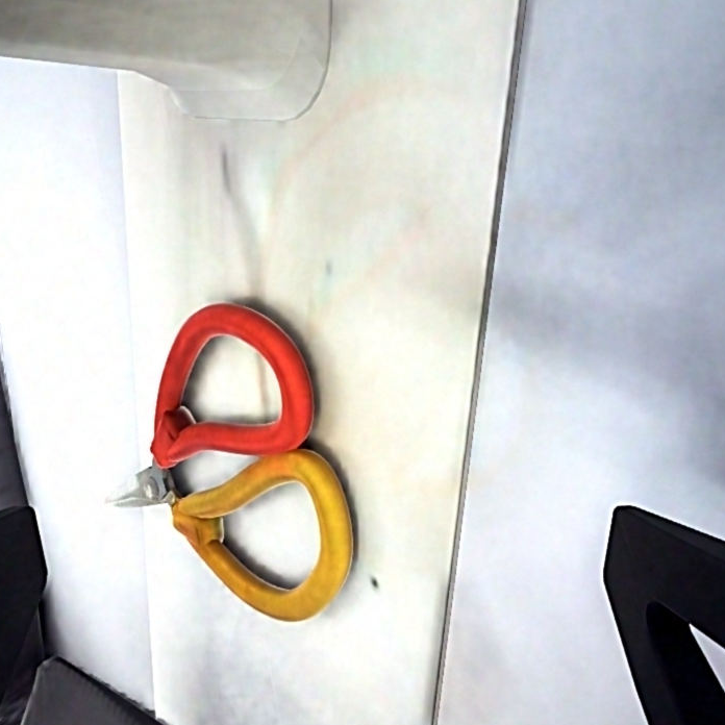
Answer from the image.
the point at x=240, y=208 range from camera: 8.1 in
the point at x=90, y=645 camera depth: 16.6 in
the point at x=650, y=178 depth: 4.6 in
camera range to the point at x=324, y=201: 7.0 in
depth of the point at x=299, y=441: 7.8 in
distance camera to the point at x=379, y=504: 7.3 in
sensor-to-point at x=335, y=144 distance: 6.7 in
